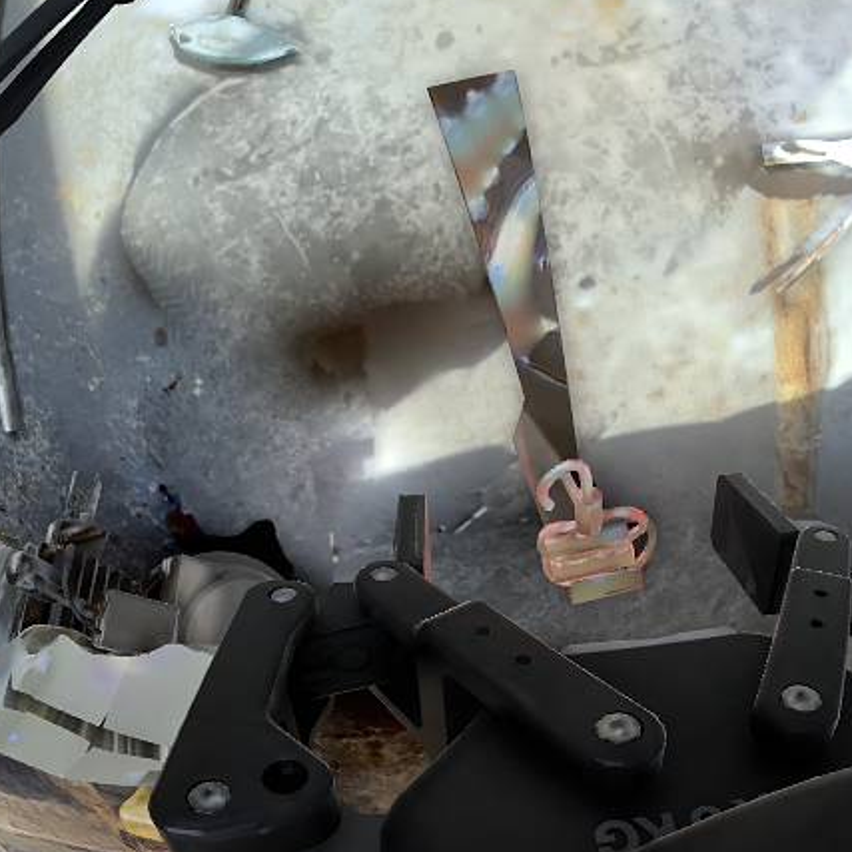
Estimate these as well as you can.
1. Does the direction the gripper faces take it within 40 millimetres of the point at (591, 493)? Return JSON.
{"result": false}
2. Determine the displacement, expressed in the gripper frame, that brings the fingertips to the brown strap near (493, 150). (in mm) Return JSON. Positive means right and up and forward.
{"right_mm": -9, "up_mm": 111, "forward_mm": 179}
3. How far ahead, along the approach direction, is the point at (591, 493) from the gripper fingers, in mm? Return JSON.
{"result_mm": 158}
